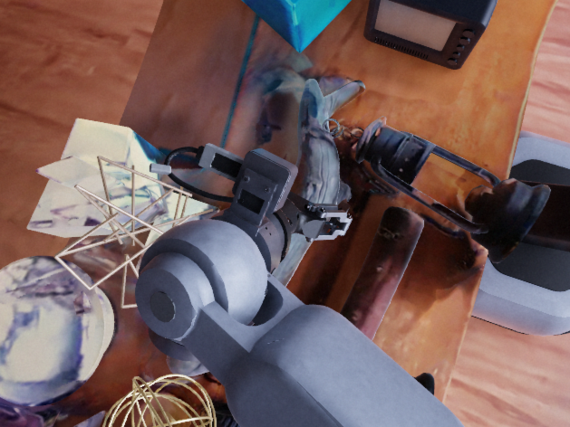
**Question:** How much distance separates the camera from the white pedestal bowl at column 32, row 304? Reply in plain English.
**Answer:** The camera is 80.0 centimetres from the white pedestal bowl at column 32, row 304.

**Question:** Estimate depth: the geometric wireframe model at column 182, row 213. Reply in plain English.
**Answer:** I'd say 81.1 centimetres.

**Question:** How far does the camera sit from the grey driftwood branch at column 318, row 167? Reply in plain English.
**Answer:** Somewhere near 79.7 centimetres.

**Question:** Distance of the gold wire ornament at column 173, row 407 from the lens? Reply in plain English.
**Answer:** The camera is 82.7 centimetres from the gold wire ornament at column 173, row 407.

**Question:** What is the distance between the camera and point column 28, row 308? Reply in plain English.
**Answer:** I'd estimate 79.9 centimetres.

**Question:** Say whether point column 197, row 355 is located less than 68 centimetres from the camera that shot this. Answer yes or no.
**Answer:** yes

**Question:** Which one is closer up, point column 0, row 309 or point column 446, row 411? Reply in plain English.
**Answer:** Point column 446, row 411 is nearer.

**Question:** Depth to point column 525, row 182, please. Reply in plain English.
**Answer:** It's roughly 121.9 centimetres from the lens.

